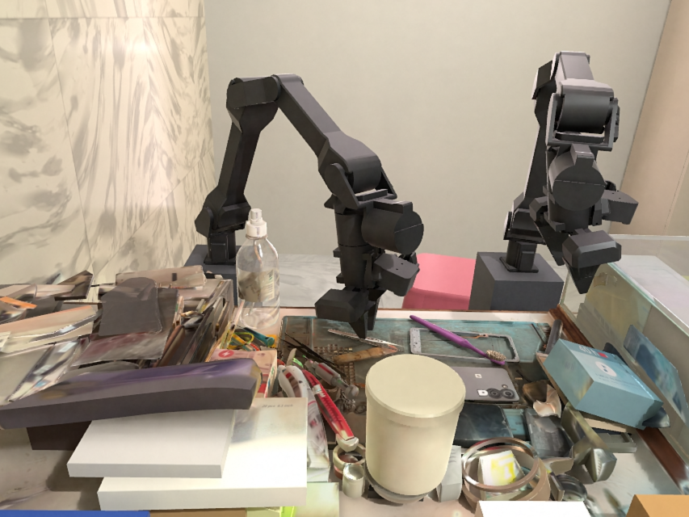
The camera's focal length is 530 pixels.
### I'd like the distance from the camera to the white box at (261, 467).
50.2 centimeters

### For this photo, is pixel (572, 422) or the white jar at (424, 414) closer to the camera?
the white jar at (424, 414)

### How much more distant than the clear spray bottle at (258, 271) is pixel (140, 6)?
80.9 centimeters

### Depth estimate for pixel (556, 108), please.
66.0 centimeters

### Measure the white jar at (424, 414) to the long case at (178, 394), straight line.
24.6 centimeters

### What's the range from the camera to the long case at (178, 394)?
53.1 centimeters

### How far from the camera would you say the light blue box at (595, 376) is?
62.6 centimeters

